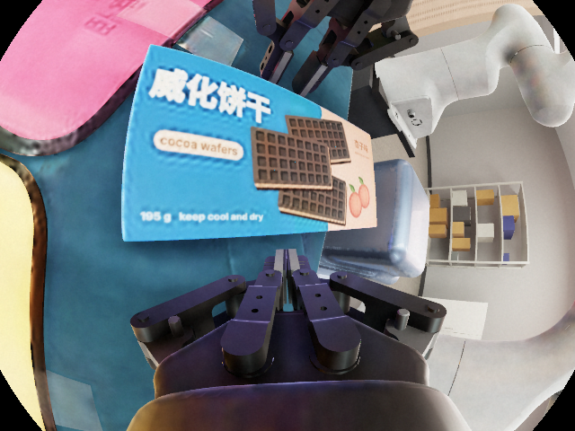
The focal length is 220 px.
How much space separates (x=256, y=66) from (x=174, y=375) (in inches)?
8.60

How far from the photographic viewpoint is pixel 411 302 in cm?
7.7

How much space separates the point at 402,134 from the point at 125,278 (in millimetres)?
496

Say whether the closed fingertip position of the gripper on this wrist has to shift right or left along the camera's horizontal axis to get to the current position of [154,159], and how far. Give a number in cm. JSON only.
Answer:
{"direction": "left", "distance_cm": 5.5}

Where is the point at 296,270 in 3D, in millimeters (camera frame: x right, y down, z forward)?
(5, 29, 115)

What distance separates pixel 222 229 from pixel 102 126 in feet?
0.323

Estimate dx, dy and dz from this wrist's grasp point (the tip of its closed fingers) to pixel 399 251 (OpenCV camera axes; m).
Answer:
(0.180, 0.024, 0.177)

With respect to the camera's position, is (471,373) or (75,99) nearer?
(75,99)

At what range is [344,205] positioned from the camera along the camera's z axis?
173 mm

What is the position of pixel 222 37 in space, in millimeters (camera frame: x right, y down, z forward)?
(-56, -154, 146)

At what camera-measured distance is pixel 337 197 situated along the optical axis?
0.546 ft

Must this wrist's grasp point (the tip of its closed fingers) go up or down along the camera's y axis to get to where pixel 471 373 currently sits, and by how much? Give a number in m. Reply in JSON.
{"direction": "down", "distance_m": 0.104}

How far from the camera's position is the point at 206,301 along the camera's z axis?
0.279 feet

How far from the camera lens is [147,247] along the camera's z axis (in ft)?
0.376

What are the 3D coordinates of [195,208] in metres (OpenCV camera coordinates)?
(-0.041, -0.003, 0.094)

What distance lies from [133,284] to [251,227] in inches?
3.16

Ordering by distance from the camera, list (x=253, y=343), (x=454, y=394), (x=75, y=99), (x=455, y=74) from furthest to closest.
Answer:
(x=455, y=74)
(x=454, y=394)
(x=75, y=99)
(x=253, y=343)

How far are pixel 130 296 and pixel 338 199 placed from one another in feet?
0.516

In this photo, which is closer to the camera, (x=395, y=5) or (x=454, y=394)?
(x=395, y=5)

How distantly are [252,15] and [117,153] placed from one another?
193mm

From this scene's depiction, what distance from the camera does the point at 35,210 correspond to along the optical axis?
64mm

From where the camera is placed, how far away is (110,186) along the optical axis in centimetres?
10.0

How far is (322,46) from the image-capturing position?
13.3cm

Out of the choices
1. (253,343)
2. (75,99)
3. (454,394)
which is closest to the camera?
(253,343)

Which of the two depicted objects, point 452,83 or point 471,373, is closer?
point 471,373

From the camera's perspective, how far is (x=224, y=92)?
103 mm

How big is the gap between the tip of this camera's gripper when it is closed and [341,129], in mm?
119
